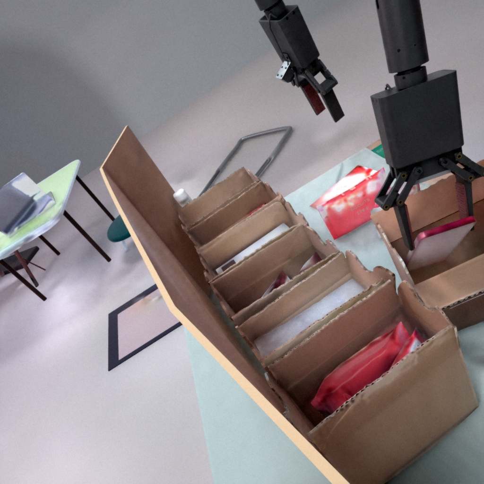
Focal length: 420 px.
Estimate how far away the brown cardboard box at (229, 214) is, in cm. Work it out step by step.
Real span ≈ 22.9 cm
Edges: (187, 233), (280, 193)
Apparent span = √((280 - 187)² + (233 - 193)²) = 101 px
Distance = focal length × real span / apparent span = 420 × 22.9 / 101 = 95.2 cm
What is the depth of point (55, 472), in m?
1.613
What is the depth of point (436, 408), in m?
0.543
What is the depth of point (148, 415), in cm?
159.5
